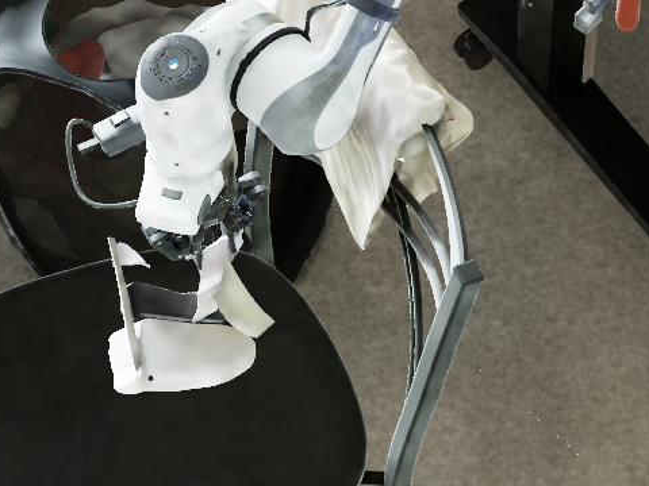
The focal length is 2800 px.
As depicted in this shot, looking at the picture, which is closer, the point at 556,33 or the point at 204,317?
the point at 204,317

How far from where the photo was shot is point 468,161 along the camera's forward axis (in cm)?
391.8

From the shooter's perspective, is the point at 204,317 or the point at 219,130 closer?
the point at 219,130

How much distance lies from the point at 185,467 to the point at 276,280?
0.266m

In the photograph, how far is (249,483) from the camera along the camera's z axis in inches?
124.77

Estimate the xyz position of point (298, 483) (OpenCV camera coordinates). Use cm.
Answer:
(-3.0, 27.3, 317.0)

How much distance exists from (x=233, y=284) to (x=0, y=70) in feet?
1.600

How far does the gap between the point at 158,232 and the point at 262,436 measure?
394mm

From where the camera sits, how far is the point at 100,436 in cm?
320.0

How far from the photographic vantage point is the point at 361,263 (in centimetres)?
384.1

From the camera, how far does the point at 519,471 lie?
12.061ft

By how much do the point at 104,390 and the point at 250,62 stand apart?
639mm

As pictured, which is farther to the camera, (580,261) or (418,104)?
(580,261)

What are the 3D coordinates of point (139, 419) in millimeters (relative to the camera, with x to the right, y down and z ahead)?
(-211, 202, 3210)

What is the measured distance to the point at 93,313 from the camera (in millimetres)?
3284

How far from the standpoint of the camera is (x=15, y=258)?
12.682 feet

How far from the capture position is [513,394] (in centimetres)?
373.3
